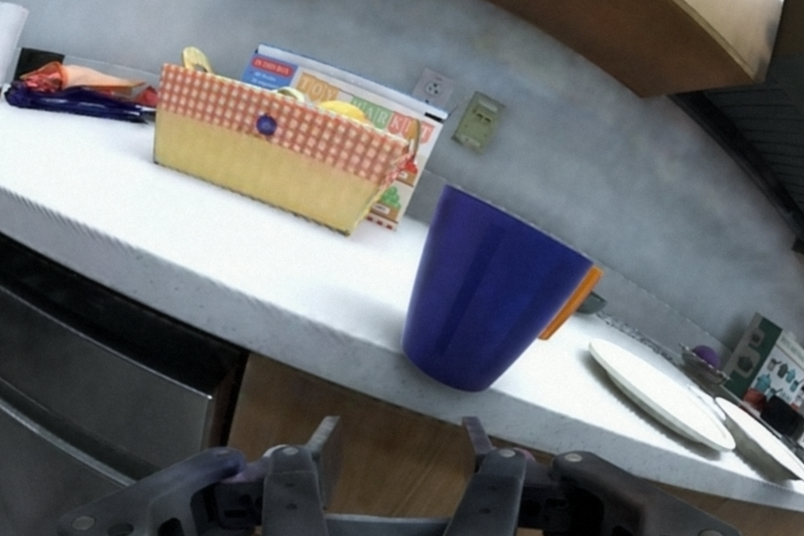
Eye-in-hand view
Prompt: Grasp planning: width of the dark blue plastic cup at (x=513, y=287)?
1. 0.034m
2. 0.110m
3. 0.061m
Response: 3.

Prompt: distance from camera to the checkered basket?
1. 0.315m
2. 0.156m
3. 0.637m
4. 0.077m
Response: 1.

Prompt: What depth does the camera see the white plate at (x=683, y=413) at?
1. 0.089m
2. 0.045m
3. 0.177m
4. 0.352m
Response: 4.

